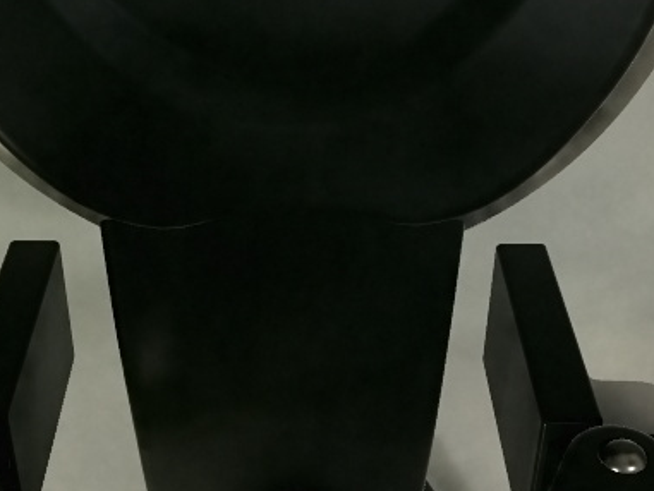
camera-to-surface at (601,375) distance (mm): 430
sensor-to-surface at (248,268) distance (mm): 126
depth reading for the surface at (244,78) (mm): 116
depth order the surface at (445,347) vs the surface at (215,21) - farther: surface at (445,347)
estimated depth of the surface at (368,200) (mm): 121
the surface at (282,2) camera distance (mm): 113
